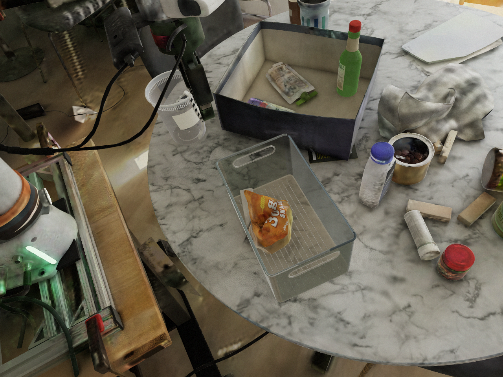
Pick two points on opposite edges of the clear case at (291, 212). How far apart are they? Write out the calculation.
Physical span: about 27.9 cm
Edge pixels: (259, 142), (323, 283)
Span in the image = sqrt((323 - 259)^2 + (283 - 142)^2) = 155 px
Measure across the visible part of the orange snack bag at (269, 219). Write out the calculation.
Physical span: about 10.3 cm
Edge pixels: (267, 196), (273, 253)
Span in the image = sqrt((273 - 267)^2 + (253 - 196)^2) = 57 px
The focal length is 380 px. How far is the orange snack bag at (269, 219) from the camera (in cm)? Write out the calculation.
Distance from the camera = focal length * physical span / span in the image = 380 * 10.3 / 57 = 68.7 cm
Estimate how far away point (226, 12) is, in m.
1.404
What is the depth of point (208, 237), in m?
0.757
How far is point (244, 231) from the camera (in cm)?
75.3
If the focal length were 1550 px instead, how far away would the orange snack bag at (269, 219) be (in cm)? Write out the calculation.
Distance from the camera = focal length * physical span / span in the image = 1550 * 10.3 / 57 = 280.1 cm
